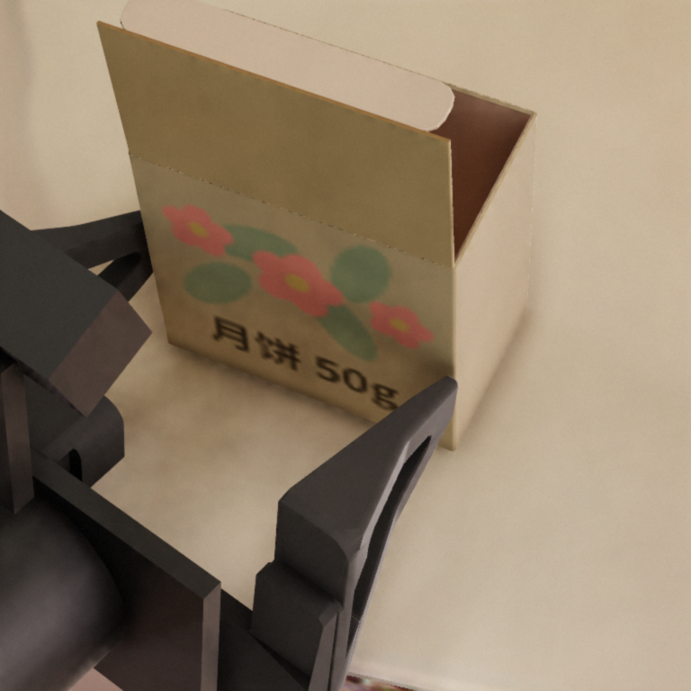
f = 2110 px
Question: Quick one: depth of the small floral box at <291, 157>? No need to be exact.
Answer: 48cm

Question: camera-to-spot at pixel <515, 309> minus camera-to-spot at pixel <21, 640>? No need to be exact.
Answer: 12cm

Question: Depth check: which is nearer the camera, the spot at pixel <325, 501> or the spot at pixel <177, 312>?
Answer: the spot at pixel <325, 501>

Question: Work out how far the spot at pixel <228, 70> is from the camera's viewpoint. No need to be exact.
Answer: 46cm

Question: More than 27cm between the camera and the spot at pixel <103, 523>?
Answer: yes

